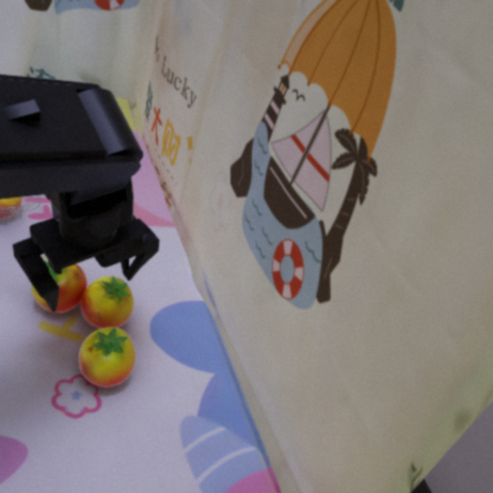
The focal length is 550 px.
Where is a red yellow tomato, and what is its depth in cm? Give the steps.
Location: (110, 347)
Endpoints: (107, 327), (107, 387)
Span in the image = 387 - 327 = 60 px
Physical span: about 7.2 cm
Depth = focal length * physical span / span in the image = 550 * 7.2 / 60 = 66.0 cm
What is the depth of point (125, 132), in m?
0.449
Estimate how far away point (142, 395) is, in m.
0.687
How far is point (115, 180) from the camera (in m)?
0.474
